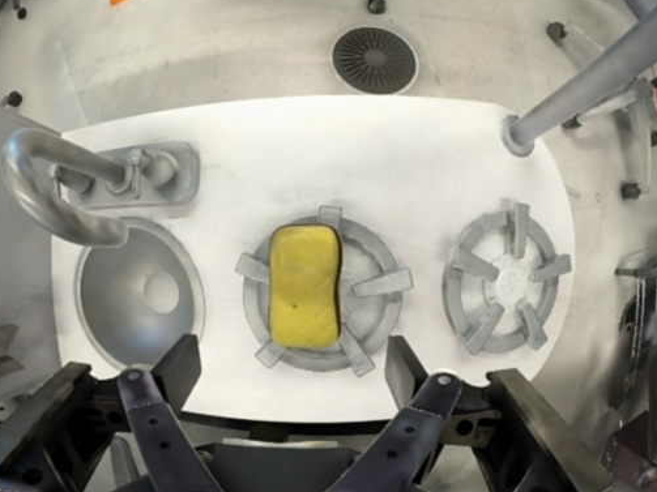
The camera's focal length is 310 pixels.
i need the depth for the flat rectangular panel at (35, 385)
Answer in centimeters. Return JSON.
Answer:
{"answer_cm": 20.4}
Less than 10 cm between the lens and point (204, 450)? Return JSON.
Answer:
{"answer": true}
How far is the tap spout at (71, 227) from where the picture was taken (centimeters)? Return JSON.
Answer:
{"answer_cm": 11.8}
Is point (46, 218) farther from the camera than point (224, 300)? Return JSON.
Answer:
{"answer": false}
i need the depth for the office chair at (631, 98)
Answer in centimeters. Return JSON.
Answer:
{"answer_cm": 54.0}
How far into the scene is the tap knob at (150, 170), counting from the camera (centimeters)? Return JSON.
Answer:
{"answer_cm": 20.7}
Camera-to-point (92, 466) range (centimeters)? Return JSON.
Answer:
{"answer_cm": 6.1}
